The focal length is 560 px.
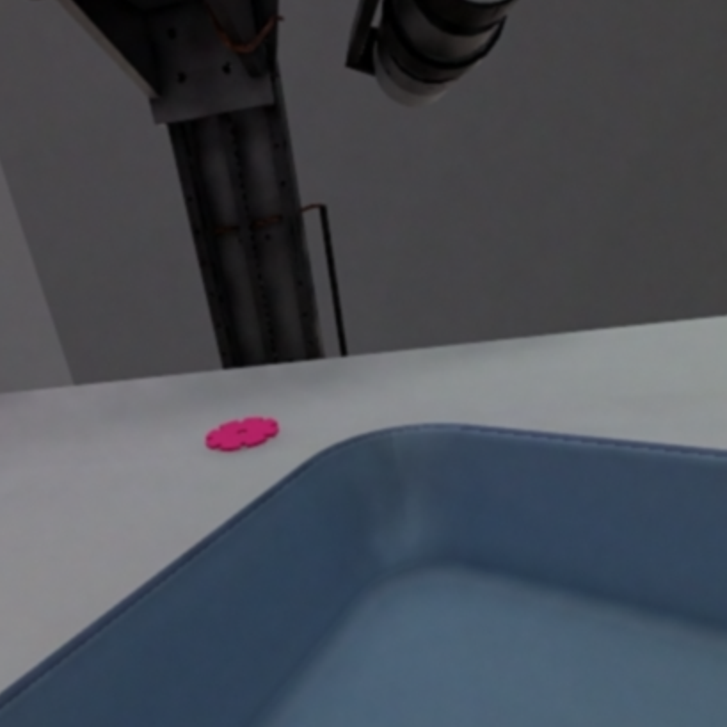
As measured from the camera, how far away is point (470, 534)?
135 mm

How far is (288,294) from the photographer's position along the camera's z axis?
76.4 centimetres

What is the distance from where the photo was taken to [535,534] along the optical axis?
12.7 cm

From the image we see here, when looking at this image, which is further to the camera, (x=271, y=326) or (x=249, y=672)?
(x=271, y=326)

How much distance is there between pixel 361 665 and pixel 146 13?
27.91 inches

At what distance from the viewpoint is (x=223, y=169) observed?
725mm

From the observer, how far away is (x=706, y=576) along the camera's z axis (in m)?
0.110

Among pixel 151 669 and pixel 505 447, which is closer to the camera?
pixel 151 669

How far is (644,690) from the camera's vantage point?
0.326 feet

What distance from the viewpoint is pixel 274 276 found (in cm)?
75.9

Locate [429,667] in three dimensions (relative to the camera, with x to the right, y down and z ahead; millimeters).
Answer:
(13, 62, 109)

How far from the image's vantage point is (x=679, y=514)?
112 mm

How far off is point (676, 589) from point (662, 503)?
0.018m

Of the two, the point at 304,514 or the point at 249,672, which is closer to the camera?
the point at 249,672

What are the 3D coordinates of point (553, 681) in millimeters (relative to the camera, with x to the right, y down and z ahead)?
(36, 61, 103)

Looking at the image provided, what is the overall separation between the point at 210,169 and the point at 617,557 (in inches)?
28.20

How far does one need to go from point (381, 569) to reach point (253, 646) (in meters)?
0.042

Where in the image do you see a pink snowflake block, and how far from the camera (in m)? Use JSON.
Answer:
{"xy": [249, 439], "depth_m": 0.236}
